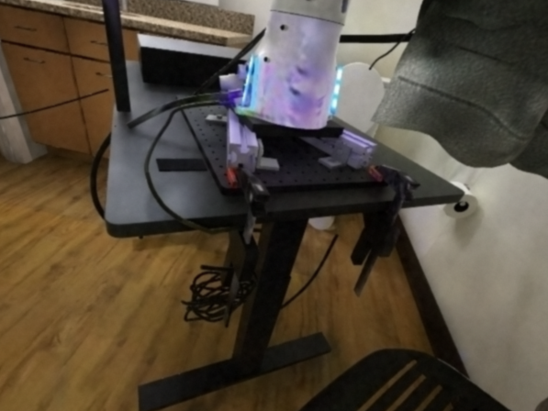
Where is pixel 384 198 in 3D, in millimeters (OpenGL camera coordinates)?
(172, 8, -451)

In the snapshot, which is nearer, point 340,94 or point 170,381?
point 170,381

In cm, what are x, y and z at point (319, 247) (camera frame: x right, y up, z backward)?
(24.1, -23.7, -151.0)

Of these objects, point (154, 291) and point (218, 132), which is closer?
point (218, 132)

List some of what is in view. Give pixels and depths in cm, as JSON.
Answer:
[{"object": "loose cord", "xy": [202, 104], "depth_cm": 44.7}]

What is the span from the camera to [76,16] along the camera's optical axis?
1306mm

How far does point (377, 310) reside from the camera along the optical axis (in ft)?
3.993

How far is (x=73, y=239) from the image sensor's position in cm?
120.7

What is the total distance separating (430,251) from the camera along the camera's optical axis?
4.282 ft

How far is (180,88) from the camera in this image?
0.806 meters

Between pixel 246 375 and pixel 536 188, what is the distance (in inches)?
40.25

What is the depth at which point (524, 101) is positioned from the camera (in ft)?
0.689

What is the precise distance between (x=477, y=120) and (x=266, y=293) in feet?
1.578

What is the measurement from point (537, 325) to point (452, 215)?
1.441ft

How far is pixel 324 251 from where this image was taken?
4.872ft

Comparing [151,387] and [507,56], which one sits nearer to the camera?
[507,56]

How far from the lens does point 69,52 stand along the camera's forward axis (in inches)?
54.76

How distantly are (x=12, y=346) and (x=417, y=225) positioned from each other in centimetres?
174.8
